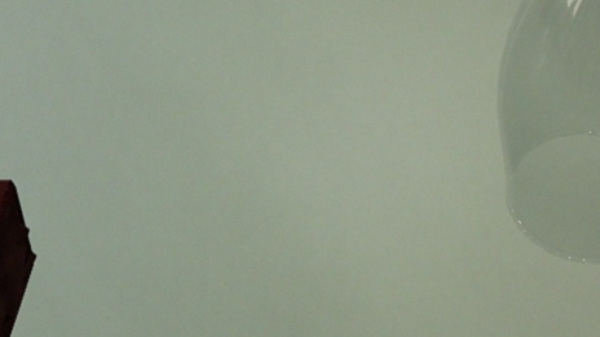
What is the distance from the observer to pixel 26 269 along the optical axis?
160mm

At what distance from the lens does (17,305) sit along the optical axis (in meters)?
0.16

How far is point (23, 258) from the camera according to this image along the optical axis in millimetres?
160

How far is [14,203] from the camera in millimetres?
154

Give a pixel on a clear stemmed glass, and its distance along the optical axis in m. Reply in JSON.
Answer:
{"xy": [598, 116], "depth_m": 0.254}

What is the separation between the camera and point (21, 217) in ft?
0.52

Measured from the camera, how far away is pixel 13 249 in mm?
154

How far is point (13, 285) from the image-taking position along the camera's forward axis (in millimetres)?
155
